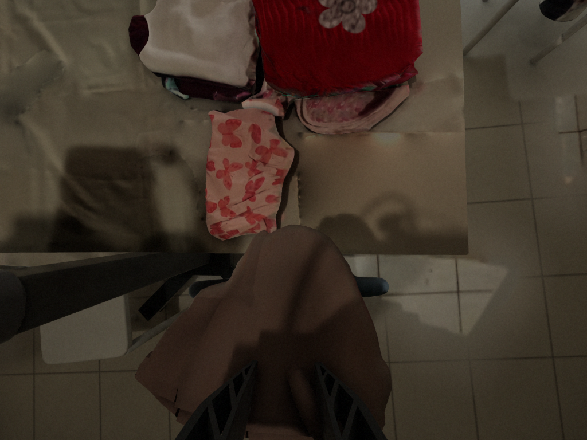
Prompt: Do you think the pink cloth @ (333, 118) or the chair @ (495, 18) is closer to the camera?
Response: the pink cloth

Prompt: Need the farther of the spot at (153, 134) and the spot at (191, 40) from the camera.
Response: the spot at (153, 134)

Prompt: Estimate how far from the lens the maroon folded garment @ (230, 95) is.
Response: roughly 43.4 cm

